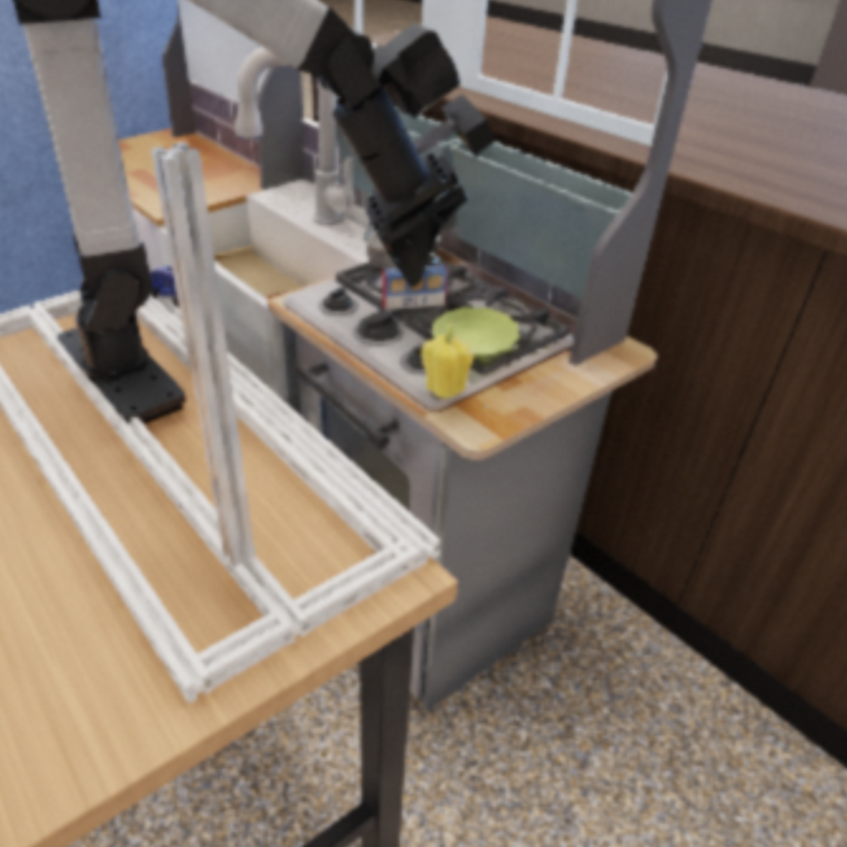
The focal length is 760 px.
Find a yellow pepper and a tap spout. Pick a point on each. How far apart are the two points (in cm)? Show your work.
Yellow pepper: pixel (451, 362), depth: about 73.9 cm
Tap spout: pixel (249, 89), depth: about 99.5 cm
Gap in the image plane: about 45.2 cm
Depth gap = 99.5 - 73.9 = 25.6 cm
Total distance = sqrt(gap in the image plane^2 + depth gap^2) = sqrt(45.2^2 + 25.6^2) = 51.9 cm
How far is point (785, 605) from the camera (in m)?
1.013
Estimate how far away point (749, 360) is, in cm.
91.5
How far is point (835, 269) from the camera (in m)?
0.795
